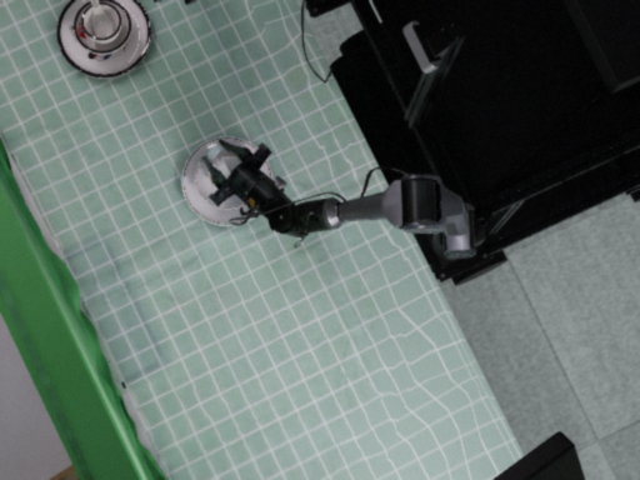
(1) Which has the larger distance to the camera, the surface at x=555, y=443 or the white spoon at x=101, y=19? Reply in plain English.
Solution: Looks like the white spoon at x=101, y=19.
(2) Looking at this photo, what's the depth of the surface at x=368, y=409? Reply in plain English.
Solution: The surface at x=368, y=409 sits about 3.18 m away.
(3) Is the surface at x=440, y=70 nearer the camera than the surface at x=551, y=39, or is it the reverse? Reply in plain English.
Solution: Looks like the surface at x=440, y=70.
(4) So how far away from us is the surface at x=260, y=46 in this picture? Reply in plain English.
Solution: Close to 3.30 m.
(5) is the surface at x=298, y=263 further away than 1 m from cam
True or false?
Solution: true
